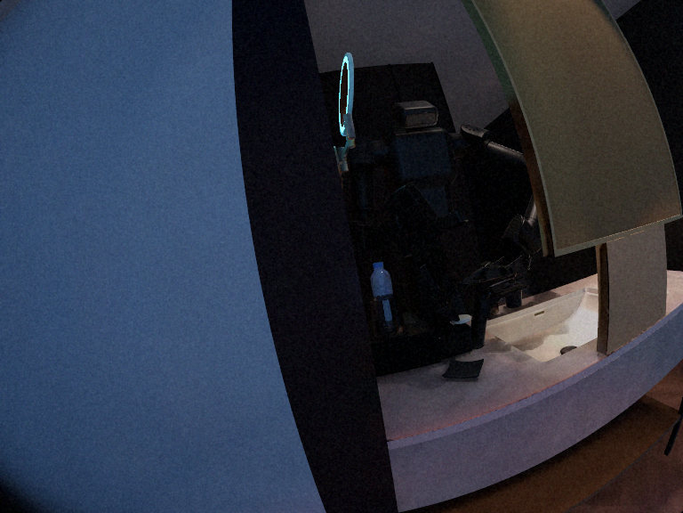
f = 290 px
Measured in 3D, the distance from the dark square soap dish at column 457, row 367 to point column 385, row 372 is 6.6 inches.
Of point column 338, row 362 and the dark square soap dish at column 457, row 367, nearest the camera position is point column 338, row 362.
The depth of point column 160, row 163 is 14.7 inches.
The Euclidean distance from point column 294, row 64 to point column 51, row 203 measures 21.2 inches.
A straight line from point column 362, row 306 to point column 338, row 362 would be 3.3 inches long.
Relative to the camera, point column 294, row 64 sits at a depth of 14.6 inches.
Of point column 362, row 306 and point column 385, row 372, nearest the camera position is point column 362, row 306.
